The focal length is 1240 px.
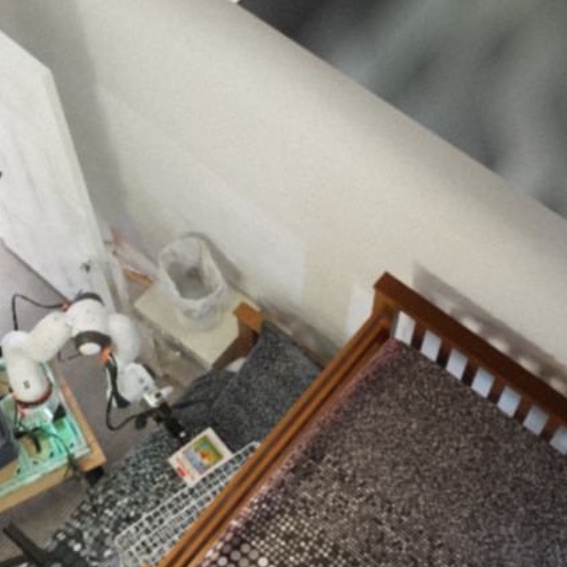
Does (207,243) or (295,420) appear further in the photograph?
(207,243)

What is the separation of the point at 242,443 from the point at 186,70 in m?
1.442

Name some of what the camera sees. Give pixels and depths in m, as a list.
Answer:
- white bin [202,275]: 4.739 m
- white room door [58,230]: 4.788 m

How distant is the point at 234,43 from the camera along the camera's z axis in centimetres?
339.3

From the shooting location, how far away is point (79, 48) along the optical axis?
4.124 metres

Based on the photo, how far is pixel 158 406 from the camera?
4.375m

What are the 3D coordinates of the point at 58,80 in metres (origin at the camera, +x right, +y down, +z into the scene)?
(-0.809, -0.728, 4.464)

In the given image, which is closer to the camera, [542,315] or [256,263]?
[542,315]

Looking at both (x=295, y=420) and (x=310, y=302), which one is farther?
(x=310, y=302)

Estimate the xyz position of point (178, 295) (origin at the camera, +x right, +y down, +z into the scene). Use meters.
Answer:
(-0.380, 0.043, 4.481)

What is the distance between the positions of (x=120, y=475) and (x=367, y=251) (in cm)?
136.1

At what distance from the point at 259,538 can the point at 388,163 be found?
1084 mm

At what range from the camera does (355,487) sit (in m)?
3.478

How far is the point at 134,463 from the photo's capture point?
452.2cm

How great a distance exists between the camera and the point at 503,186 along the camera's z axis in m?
3.021

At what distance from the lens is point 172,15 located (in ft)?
11.516

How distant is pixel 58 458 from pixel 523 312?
187.1 centimetres

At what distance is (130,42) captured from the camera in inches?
150.62
